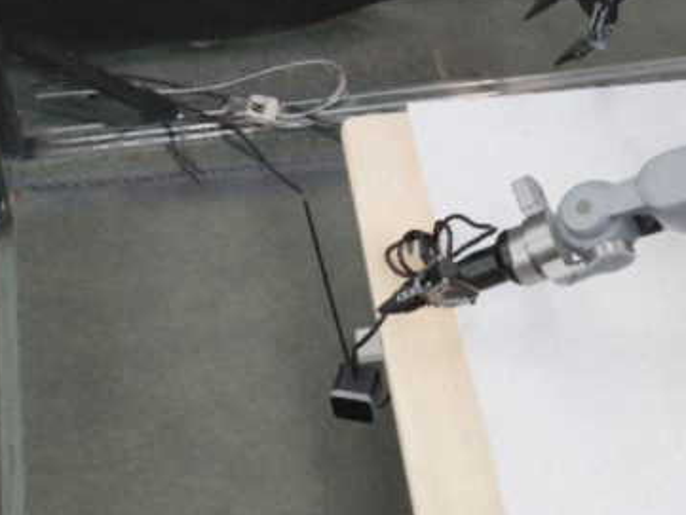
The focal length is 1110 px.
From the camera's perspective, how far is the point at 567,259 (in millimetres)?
1319

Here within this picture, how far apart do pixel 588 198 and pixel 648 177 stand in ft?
0.239

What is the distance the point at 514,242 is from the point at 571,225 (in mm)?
77

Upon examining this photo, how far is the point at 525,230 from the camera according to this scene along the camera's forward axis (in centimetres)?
131.6

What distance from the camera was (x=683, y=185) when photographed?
120.7 centimetres

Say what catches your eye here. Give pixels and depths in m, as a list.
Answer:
- black cube power strip (350, 401): 1.554 m

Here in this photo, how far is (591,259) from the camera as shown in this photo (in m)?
1.270

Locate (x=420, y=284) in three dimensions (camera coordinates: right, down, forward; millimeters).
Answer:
(100, 33, 1383)

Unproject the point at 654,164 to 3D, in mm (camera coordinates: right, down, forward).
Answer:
(349, -104, 1235)

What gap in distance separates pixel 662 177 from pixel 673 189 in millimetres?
20

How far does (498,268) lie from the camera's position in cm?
133.6

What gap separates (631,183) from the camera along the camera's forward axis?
1.248 metres

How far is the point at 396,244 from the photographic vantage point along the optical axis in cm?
155.1

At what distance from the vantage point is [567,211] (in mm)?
1280
